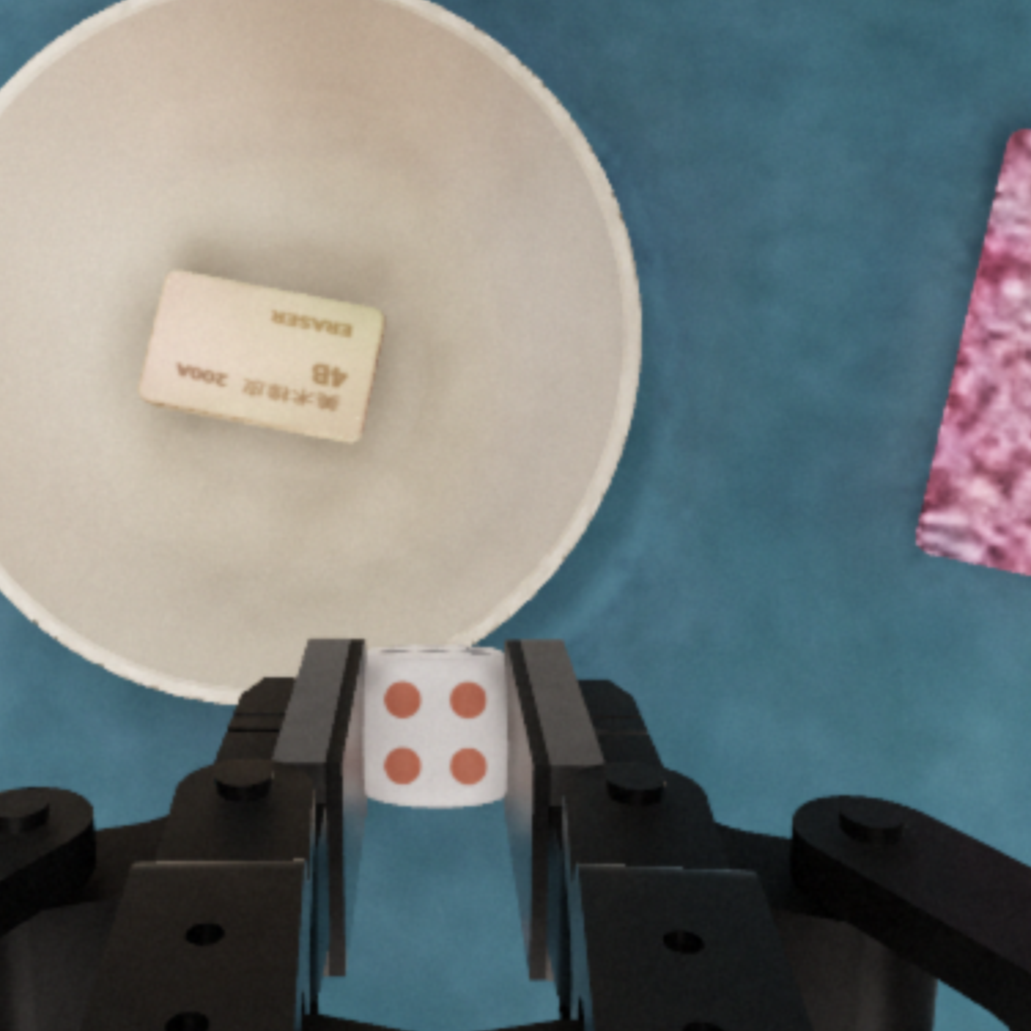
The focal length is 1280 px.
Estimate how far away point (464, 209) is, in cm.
23.7
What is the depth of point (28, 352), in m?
0.232
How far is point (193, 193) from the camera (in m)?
0.244
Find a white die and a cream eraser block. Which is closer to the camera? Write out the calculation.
White die: at (462, 736), depth ≈ 14.8 cm
Cream eraser block: at (319, 360), depth ≈ 23.6 cm
Compare the depths: 14.8 < 23.6
Closer to the camera: white die
